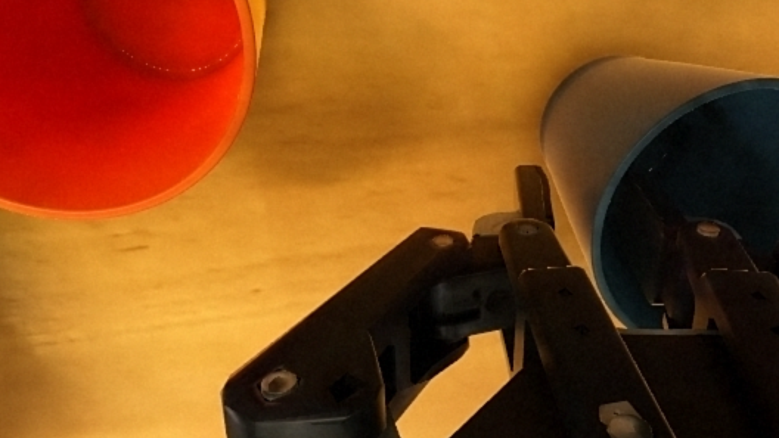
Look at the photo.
fingertips to the point at (x=592, y=106): 27 mm
